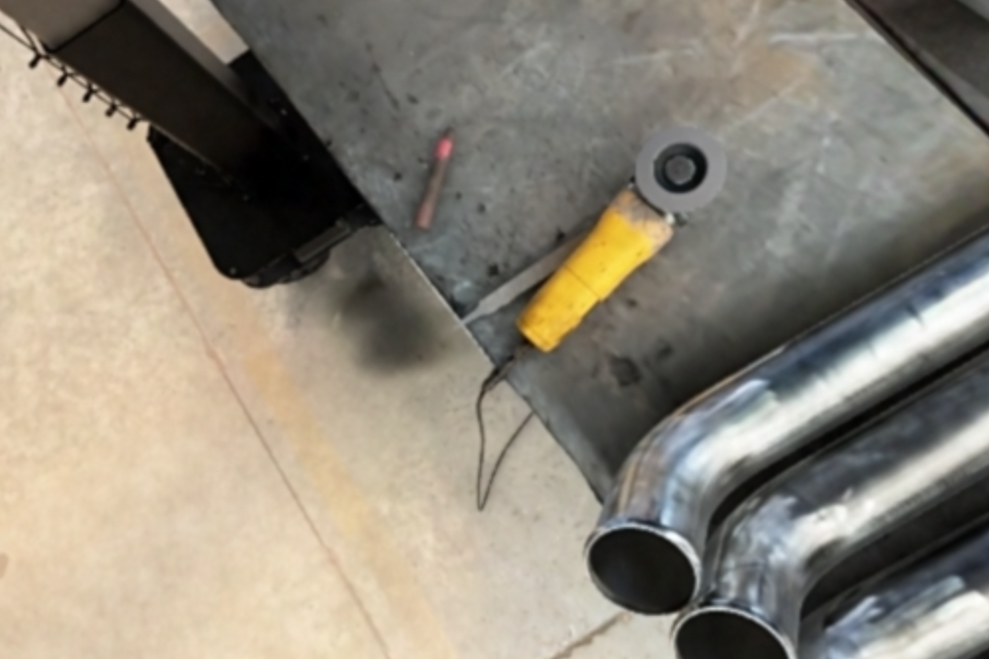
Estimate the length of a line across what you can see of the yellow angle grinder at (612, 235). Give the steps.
Real size ≈ 28.9 cm
Edge pixels: (519, 329), (712, 136)
Size in pixels = √((712 − 519)² + (329 − 136)²) = 273 px
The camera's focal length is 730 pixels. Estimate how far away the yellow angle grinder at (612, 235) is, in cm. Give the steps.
Distance from the camera = focal length × real size ÷ size in pixels = 730 × 28.9 ÷ 273 = 77.3 cm
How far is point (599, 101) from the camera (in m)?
0.898
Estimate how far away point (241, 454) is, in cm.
190.8
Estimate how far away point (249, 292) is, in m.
1.964
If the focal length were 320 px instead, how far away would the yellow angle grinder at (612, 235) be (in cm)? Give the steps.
Distance from the camera = focal length × real size ÷ size in pixels = 320 × 28.9 ÷ 273 = 33.9 cm
